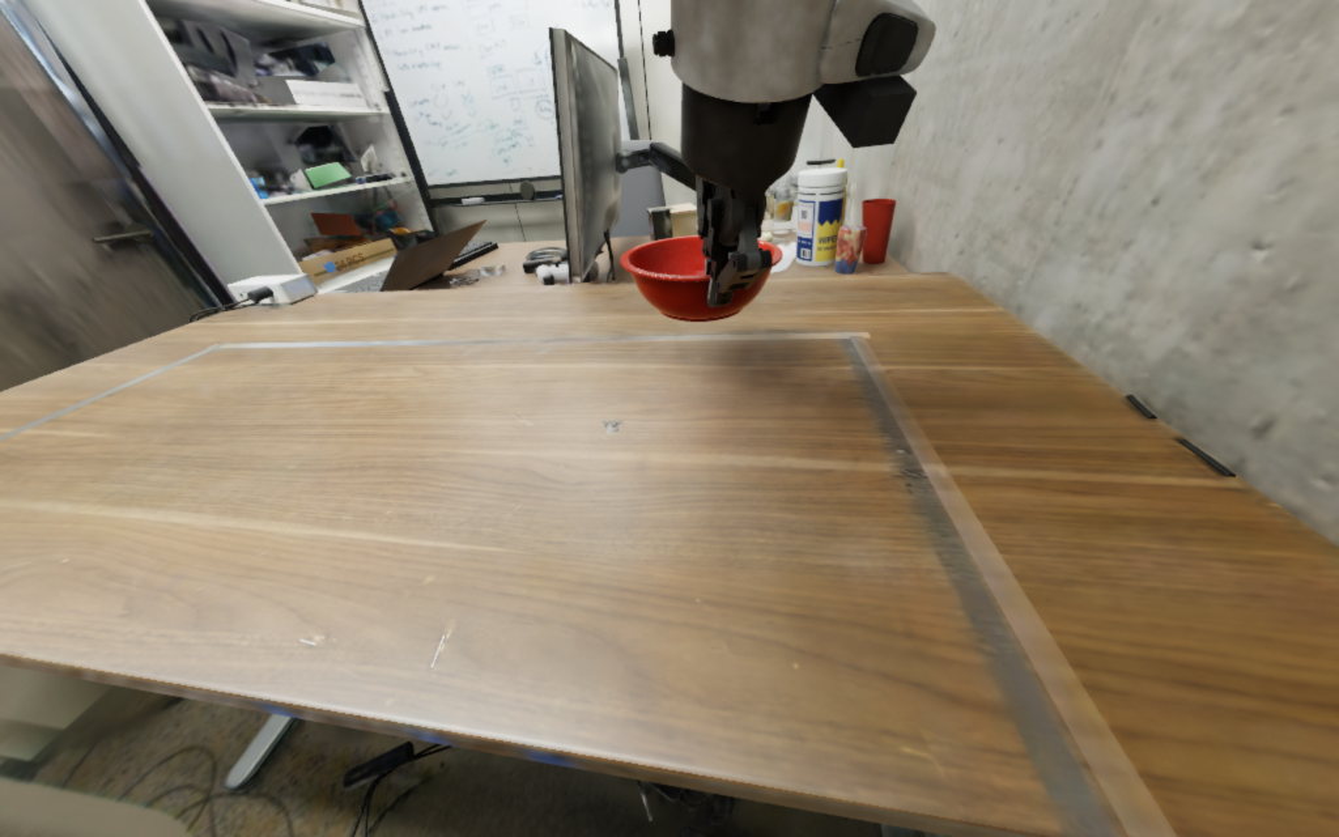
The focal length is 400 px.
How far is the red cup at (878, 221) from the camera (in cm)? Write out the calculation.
Actual size ≈ 14.5 cm
Edges: (878, 198), (878, 263)
Size in pixels = 263 − 198 = 65 px
Depth = focal length × actual size / size in pixels = 400 × 14.5 / 65 = 89.2 cm
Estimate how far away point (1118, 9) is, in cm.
42.3
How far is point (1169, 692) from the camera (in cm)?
19.9
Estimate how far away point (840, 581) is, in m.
0.260
